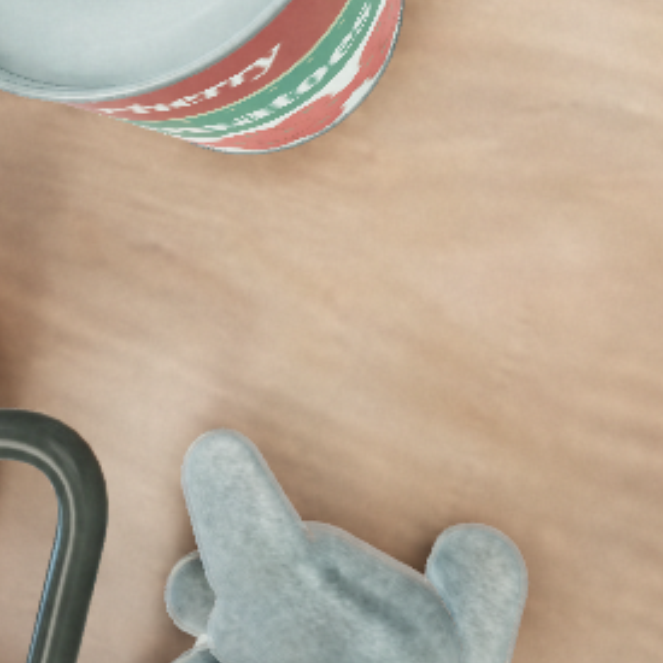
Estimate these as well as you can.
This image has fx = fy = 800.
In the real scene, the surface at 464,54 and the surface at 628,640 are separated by 11 cm, point to point.
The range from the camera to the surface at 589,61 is 15 cm.
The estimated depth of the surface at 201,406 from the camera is 17 cm.
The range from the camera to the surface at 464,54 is 15 cm.
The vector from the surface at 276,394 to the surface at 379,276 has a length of 3 cm.
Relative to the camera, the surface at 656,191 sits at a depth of 15 cm.
